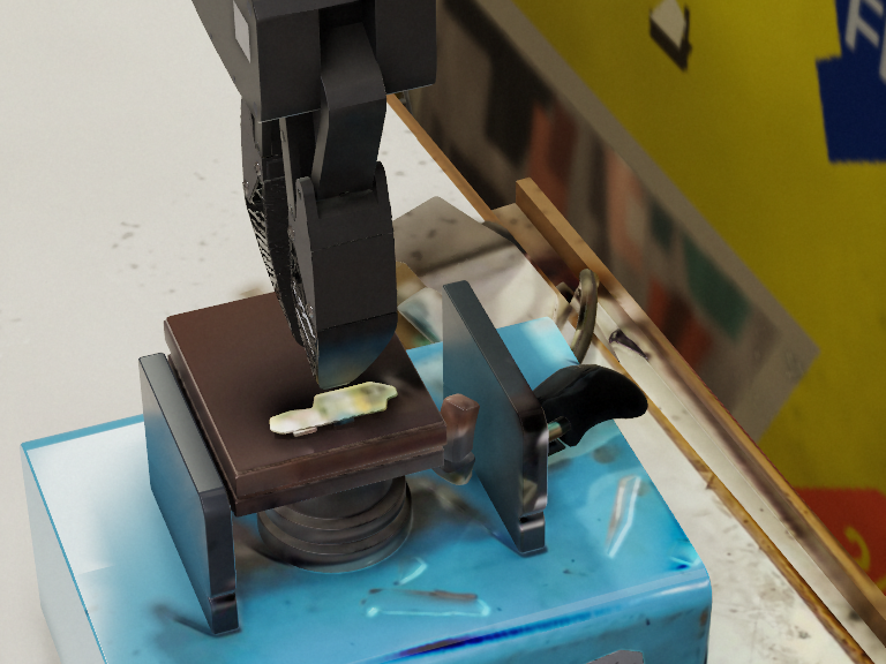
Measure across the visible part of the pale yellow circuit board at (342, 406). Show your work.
True span ~ 4.4 cm
Endpoints: (270, 425), (396, 392)
Span in the image = sqrt((396 - 270)**2 + (425 - 392)**2) = 130 px
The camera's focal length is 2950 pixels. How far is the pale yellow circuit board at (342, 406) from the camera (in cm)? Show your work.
Depth = focal length * true span / span in the image = 2950 * 4.4 / 130 = 99.8 cm
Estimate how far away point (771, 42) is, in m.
1.76
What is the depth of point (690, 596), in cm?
102.4
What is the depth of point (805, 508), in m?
1.23
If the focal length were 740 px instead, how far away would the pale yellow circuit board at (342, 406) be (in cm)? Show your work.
Depth = focal length * true span / span in the image = 740 * 4.4 / 130 = 25.0 cm
